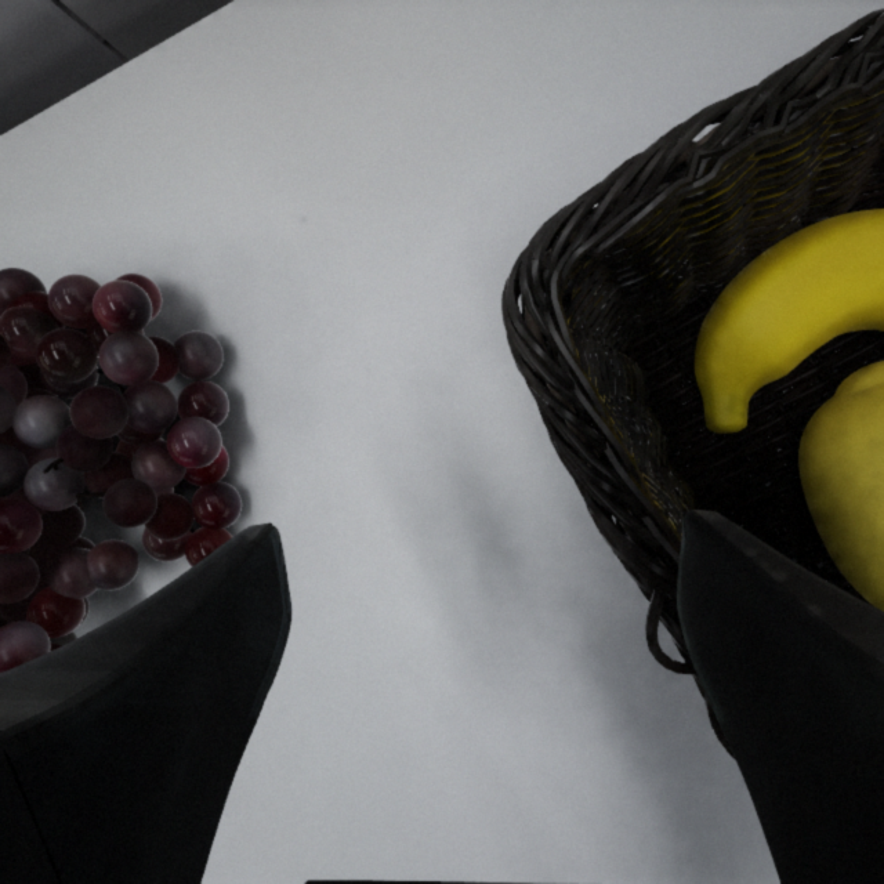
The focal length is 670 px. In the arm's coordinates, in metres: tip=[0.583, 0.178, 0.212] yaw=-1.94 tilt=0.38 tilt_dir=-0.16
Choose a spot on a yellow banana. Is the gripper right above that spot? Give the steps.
Yellow banana: at (800, 307)
Where the gripper would land: (510, 479)
Error right in the picture ≈ 0.085 m
Error up in the picture ≈ 0.053 m
Picture right, in the arm's axes = (cos(yaw), sin(yaw)) = (cos(-1.94), sin(-1.94)) = (-0.361, -0.933)
Picture up, in the arm's axes = (-sin(yaw), cos(yaw)) = (0.933, -0.361)
Move = error right × picture right + error up × picture up = 0.085 × (-0.361, -0.933) + 0.053 × (0.933, -0.361) = (0.019, -0.098) m
Goal = tip + move = (0.583, 0.178) + (0.019, -0.098) = (0.602, 0.080) m
Distance to move = √(0.019² + (-0.098)²) = 0.100 m
Lined up (within 0.02 m)? 0.100 ≥ 0.02, so no
